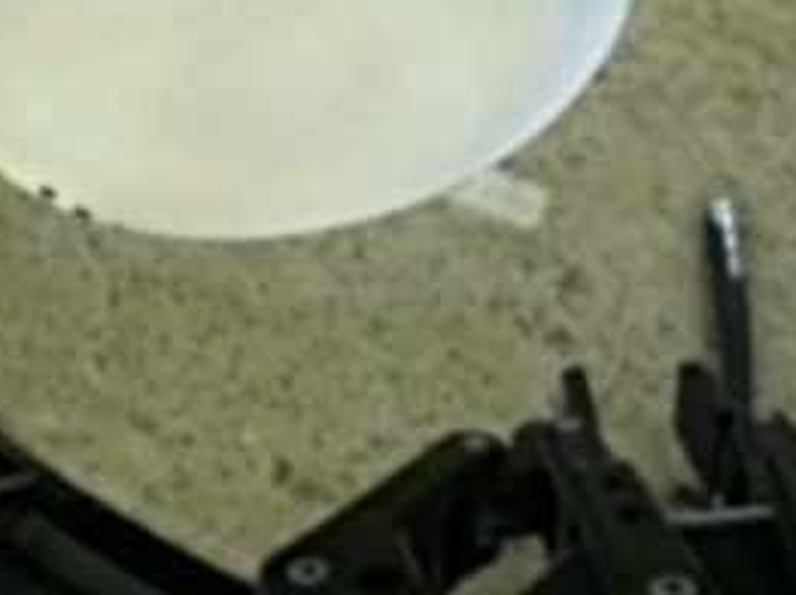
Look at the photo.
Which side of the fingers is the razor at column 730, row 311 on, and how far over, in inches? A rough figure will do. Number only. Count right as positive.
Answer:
2
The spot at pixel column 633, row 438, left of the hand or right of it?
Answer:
right
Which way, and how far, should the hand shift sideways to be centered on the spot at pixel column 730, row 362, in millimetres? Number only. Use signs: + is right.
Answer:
46
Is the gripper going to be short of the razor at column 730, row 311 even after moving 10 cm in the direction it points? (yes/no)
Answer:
no
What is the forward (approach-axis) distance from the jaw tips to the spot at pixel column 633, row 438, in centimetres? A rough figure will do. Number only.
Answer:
4
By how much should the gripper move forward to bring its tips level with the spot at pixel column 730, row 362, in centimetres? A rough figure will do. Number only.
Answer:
5
